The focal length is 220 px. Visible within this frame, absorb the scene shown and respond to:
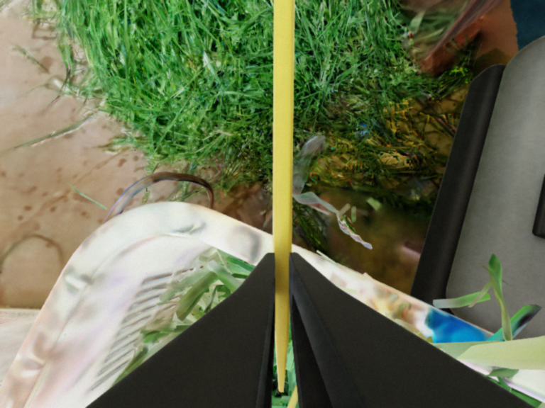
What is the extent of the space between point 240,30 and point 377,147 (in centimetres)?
36.6

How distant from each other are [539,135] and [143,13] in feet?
2.194

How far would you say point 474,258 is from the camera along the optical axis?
308mm

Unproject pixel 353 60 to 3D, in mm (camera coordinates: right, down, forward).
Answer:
(186, -329, 511)

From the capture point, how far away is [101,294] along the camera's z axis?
0.143 m

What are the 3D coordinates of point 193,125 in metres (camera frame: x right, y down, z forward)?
(-0.175, -0.175, 0.493)

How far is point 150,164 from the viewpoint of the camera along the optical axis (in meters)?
0.532

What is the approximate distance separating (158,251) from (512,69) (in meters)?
0.583

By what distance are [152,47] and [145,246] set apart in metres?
0.468

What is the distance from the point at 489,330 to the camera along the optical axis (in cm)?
28.4

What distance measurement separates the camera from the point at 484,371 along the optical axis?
0.108 m

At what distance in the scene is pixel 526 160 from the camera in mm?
304

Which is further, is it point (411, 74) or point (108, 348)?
point (411, 74)

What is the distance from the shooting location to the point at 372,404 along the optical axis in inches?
0.80

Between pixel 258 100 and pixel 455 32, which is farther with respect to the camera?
pixel 455 32

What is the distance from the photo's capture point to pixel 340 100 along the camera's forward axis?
20.06 inches

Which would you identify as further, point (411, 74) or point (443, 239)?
point (411, 74)
